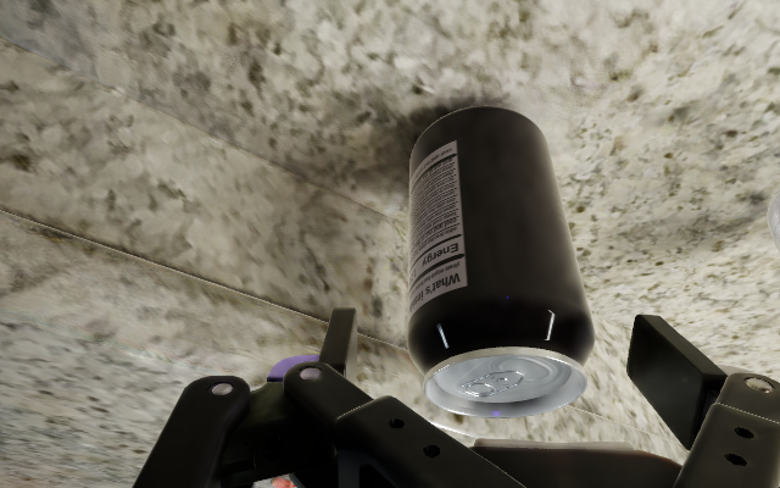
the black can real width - 6.1 centimeters.
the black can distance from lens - 15.2 centimeters.
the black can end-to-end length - 12.6 centimeters.
